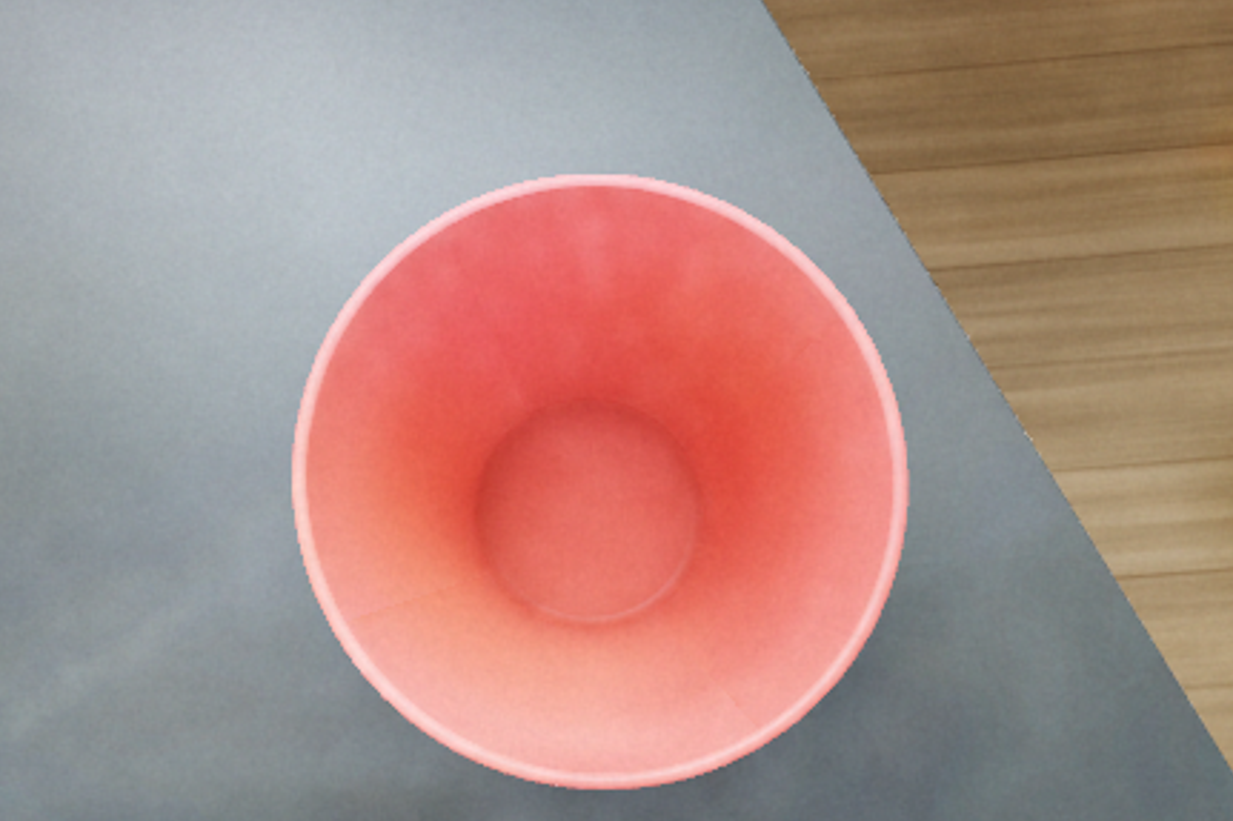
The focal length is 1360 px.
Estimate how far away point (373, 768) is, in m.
0.268
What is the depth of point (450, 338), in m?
0.213
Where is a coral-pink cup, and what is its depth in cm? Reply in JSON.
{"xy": [570, 564], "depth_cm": 27.0}
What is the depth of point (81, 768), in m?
0.271
